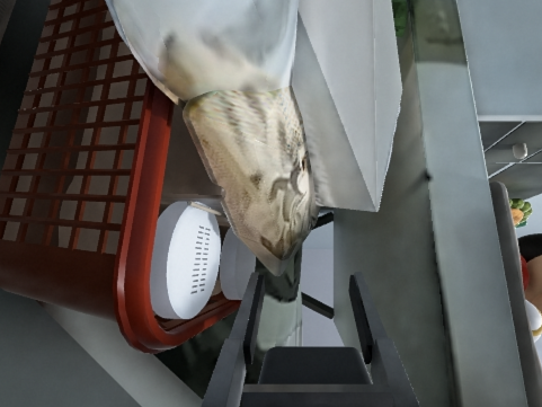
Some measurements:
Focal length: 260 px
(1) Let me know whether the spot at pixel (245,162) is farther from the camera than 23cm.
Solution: no
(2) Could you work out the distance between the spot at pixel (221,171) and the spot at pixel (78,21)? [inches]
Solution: Estimated: 4.1in.
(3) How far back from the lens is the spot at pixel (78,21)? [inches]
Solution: Its depth is about 5.4in.
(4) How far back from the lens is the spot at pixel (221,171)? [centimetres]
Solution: Approximately 11.1cm.
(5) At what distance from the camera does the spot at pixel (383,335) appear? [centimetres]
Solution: It's roughly 10.8cm from the lens.
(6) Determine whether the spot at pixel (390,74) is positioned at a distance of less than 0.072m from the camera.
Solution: no
